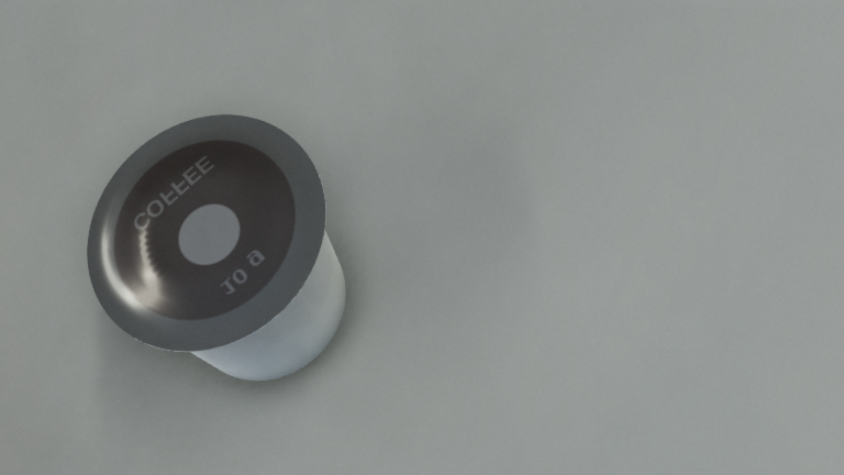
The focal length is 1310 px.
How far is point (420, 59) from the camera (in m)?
0.313
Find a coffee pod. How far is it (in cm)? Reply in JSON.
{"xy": [181, 228], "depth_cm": 25.8}
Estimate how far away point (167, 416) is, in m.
0.294
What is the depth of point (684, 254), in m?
0.281
